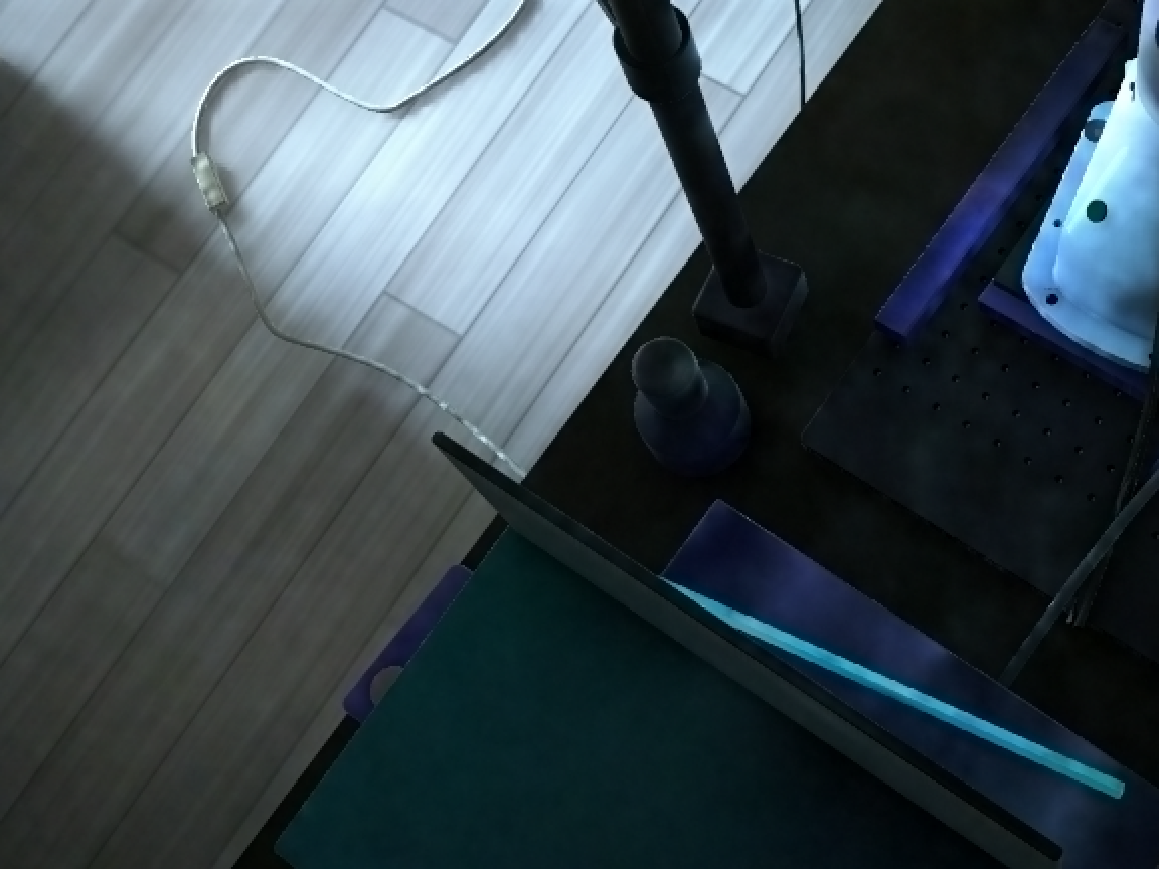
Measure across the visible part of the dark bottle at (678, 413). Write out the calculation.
True size ≈ 7.6 cm
Edge pixels: (648, 444), (724, 368)
Size in pixels = √((724 − 648)² + (444 − 368)²) = 107 px
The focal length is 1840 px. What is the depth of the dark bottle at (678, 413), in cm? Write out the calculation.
Distance from the camera = focal length × true size / size in pixels = 1840 × 7.6 / 107 = 130.7 cm
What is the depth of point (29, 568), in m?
2.224
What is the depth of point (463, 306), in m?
2.224
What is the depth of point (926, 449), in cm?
128.8
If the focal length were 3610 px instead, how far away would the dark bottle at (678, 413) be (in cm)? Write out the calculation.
Distance from the camera = focal length × true size / size in pixels = 3610 × 7.6 / 107 = 256.4 cm
